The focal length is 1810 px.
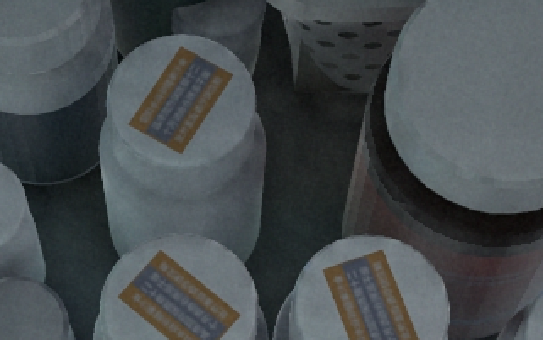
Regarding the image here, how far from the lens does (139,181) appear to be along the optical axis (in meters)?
0.477

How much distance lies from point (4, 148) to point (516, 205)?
16.4 cm

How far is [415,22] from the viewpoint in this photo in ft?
1.466

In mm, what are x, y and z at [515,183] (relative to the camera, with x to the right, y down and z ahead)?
(58, 3, 433)

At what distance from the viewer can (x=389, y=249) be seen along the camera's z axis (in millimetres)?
450

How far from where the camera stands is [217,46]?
473mm

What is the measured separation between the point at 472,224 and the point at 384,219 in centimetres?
3.3

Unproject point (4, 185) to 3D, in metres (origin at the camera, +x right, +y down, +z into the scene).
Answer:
(-0.073, 0.004, 0.490)

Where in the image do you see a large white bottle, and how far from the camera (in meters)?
(205, 181), 0.471 meters

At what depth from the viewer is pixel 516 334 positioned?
1.509 ft

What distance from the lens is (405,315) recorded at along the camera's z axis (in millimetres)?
444

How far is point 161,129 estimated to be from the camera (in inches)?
18.23

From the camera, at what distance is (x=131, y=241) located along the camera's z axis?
0.516 meters
